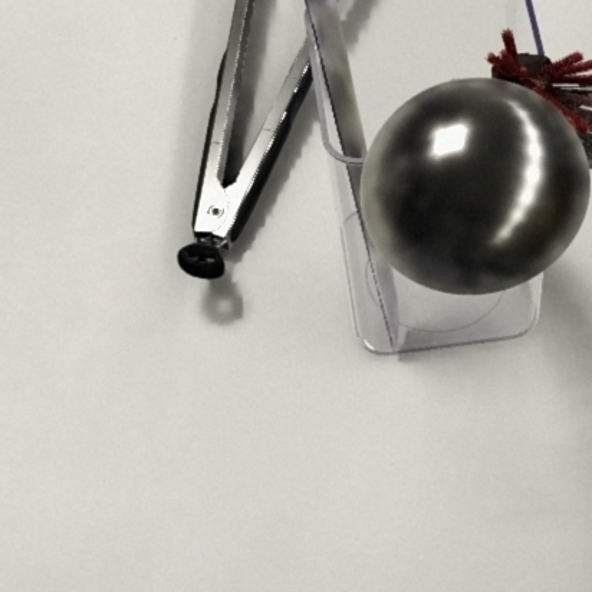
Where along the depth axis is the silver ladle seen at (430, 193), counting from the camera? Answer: ~0.709 m
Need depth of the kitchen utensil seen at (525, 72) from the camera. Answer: ~0.756 m
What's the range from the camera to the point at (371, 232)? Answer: ~0.735 m
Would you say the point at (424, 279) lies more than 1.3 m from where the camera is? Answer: No
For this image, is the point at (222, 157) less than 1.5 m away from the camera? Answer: Yes
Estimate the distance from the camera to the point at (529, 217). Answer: ~0.707 m
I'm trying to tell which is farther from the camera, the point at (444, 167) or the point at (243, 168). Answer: The point at (243, 168)
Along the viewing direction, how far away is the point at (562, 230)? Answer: ~0.716 m
